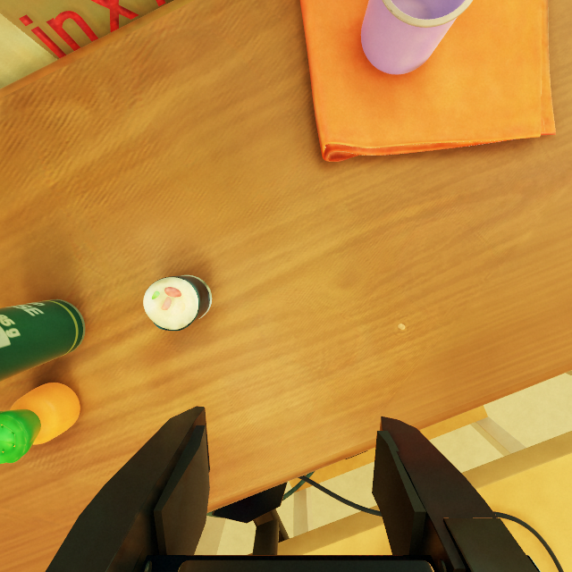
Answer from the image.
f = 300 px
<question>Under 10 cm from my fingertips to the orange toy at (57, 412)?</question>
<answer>No</answer>
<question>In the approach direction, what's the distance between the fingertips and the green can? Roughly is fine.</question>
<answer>That'd be 7 cm.</answer>
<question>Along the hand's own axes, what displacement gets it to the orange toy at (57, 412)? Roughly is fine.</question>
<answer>The fingertips will meet the orange toy at (57, 412) after a gripper-frame move of 15 cm to the left, 5 cm down and 9 cm forward.</answer>
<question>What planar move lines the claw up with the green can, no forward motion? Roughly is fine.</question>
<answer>Just 15 cm to the left and 1 cm up.</answer>
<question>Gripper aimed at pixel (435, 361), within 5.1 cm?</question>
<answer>No</answer>
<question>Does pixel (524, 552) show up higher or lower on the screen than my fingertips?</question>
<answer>In the image, pixel (524, 552) appears lower than the fingertips.</answer>
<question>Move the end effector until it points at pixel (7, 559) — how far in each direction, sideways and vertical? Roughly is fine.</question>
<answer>Just 22 cm to the left and 18 cm down.</answer>
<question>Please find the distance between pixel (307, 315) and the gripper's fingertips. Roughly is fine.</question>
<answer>Roughly 11 cm.</answer>
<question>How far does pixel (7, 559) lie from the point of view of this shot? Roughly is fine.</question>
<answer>Approximately 23 cm.</answer>
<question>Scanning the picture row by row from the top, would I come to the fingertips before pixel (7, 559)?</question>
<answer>Yes.</answer>
